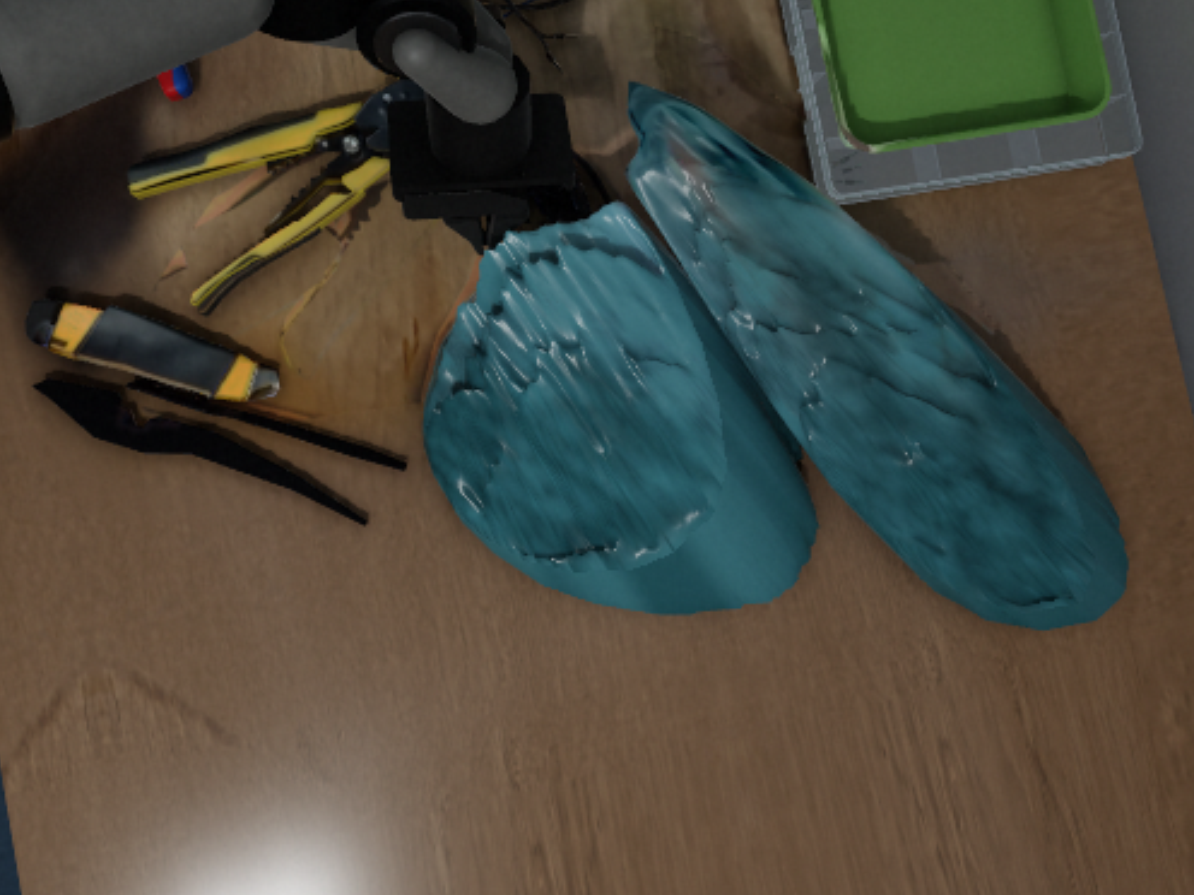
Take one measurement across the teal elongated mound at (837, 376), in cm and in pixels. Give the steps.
Real span ≈ 12.3 cm
Endpoints: (787, 425), (929, 287)
Span in pixels = √((929 - 787)² + (425 - 287)²) = 198 px
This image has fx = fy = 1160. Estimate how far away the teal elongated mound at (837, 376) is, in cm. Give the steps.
Distance = focal length · real span / span in pixels = 1160 · 12.3 / 198 = 72.1 cm
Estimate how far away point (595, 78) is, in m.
0.78
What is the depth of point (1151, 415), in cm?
79.9
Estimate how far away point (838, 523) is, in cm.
76.8
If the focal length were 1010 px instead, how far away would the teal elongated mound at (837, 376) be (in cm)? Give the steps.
Distance = focal length · real span / span in pixels = 1010 · 12.3 / 198 = 62.7 cm
